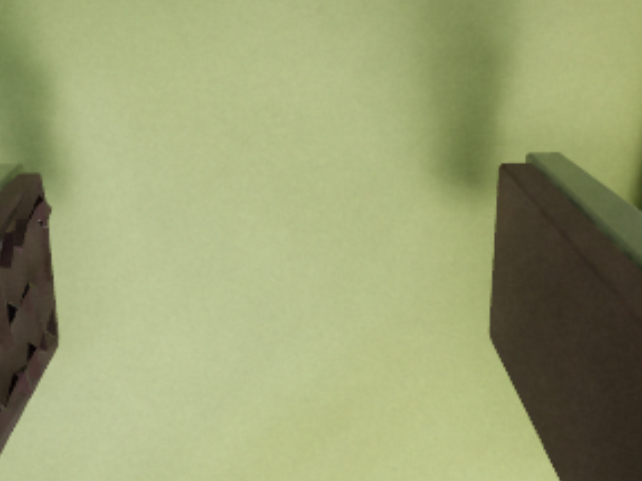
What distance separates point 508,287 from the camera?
approximately 9.1 cm
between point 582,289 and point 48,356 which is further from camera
point 48,356
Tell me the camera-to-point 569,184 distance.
approximately 8.4 cm
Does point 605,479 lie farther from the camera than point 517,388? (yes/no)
no
